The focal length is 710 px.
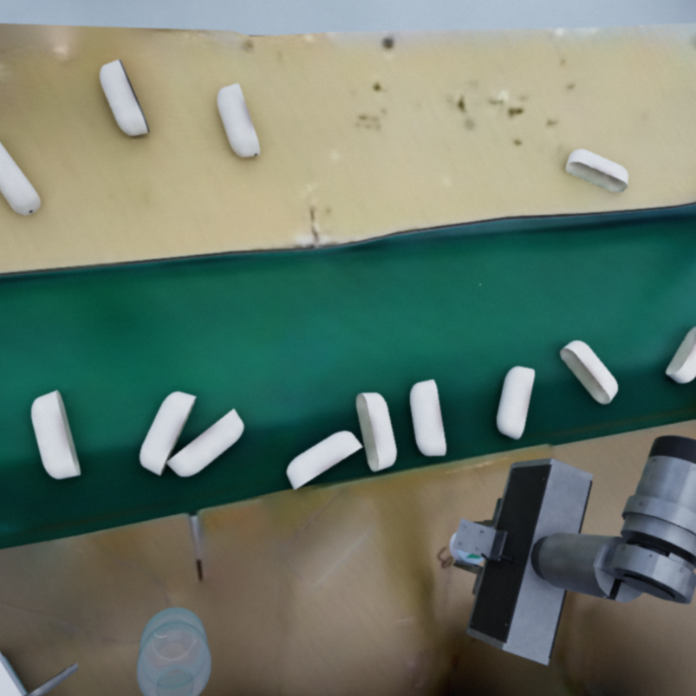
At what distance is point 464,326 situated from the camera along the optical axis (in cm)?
109.1

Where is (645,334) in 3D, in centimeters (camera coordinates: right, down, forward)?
(49.7, -2.3, 116.8)

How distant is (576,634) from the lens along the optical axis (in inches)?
39.76

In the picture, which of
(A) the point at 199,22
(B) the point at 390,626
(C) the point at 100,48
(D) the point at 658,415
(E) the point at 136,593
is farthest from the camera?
(A) the point at 199,22

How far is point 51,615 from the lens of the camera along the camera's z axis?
0.86 metres

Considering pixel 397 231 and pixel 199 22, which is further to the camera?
pixel 199 22

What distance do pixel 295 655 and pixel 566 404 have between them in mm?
545

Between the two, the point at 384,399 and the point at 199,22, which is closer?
the point at 384,399

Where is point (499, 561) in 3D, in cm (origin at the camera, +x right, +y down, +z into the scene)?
(13.4, 18.8, 62.3)

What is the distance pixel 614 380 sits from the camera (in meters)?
1.10

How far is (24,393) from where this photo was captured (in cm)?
92.2

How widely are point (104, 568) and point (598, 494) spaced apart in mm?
703

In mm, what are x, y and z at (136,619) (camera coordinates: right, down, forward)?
(-258, 331, 880)

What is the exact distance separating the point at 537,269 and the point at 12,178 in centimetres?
77.9

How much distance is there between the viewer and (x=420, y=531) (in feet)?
3.24

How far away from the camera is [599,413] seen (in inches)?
43.94

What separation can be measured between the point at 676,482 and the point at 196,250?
72.3 centimetres

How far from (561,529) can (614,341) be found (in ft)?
2.08

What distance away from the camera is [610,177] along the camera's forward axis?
1.19 metres

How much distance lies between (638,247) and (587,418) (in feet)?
1.06

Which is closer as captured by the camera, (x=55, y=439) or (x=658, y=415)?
(x=55, y=439)

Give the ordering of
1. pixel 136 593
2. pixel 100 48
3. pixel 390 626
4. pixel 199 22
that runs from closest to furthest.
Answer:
1. pixel 136 593
2. pixel 390 626
3. pixel 100 48
4. pixel 199 22

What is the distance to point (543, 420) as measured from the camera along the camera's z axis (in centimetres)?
109.0
